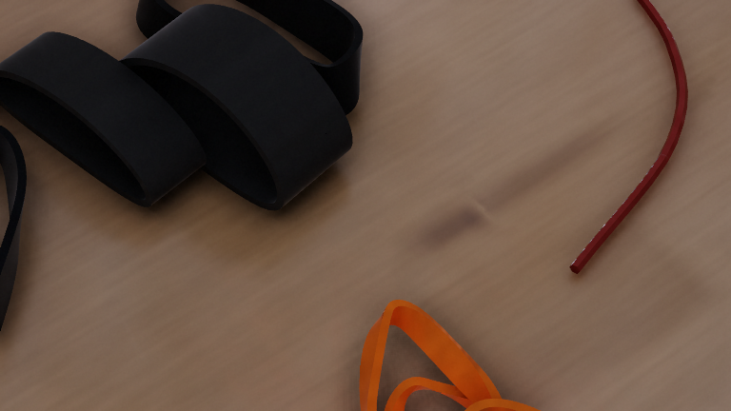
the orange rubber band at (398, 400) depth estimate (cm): 39.3
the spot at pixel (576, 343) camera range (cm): 41.7
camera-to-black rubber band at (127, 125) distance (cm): 43.0
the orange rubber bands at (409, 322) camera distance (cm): 39.6
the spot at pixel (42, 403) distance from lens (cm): 40.3
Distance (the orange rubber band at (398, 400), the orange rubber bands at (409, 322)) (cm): 1.5
